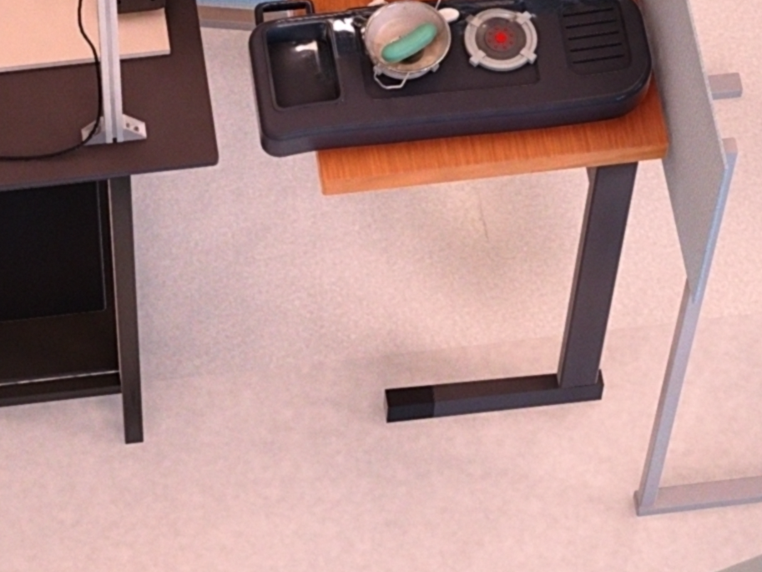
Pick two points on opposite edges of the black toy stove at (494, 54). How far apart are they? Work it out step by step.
Physical size ≈ 45.5 cm
Edges: (251, 82), (647, 38)
Size in the image = √((647 − 251)² + (82 − 38)²) = 398 px
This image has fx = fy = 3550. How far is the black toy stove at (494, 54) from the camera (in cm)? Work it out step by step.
Depth = focal length × physical size / size in the image = 3550 × 45.5 / 398 = 405.8 cm
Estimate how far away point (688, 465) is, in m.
4.615
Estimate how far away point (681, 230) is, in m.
4.049
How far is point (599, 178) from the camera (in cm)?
415.3
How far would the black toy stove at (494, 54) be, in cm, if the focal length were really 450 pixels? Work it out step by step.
Depth = focal length × physical size / size in the image = 450 × 45.5 / 398 = 51.4 cm
